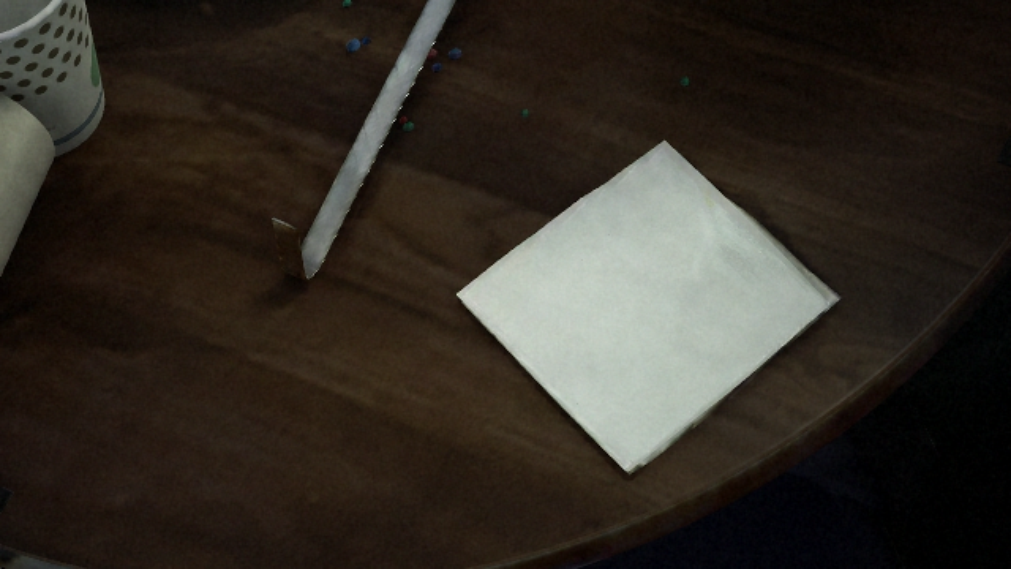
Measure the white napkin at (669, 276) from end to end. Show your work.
Physical span ≈ 12.3 cm
Edge pixels: (546, 390), (742, 210)
Span in pixels = √((742 - 546)² + (390 - 210)²) = 266 px
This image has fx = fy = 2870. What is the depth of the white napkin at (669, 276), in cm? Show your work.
Distance = focal length × physical span / span in pixels = 2870 × 12.3 / 266 = 132.7 cm
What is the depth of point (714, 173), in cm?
131.8
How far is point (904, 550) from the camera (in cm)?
235.3
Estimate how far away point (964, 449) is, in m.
2.393
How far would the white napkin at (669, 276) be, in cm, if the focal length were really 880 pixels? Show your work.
Distance = focal length × physical span / span in pixels = 880 × 12.3 / 266 = 40.7 cm
